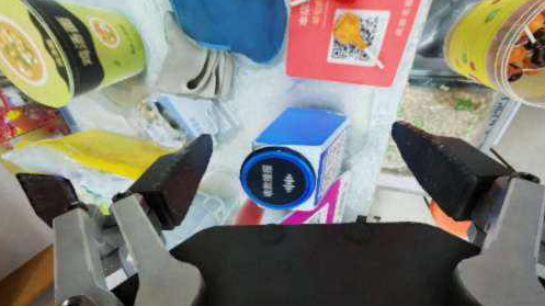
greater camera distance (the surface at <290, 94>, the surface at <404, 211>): The surface at <404, 211>.
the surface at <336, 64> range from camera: 24.5 cm.
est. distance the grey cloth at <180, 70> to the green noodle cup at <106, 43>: 8.7 cm.
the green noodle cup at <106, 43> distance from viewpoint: 25.3 cm.
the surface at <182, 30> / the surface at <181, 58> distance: 2.9 cm.
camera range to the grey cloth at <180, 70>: 25.1 cm.
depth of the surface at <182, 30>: 25.1 cm.
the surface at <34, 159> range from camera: 30.3 cm.
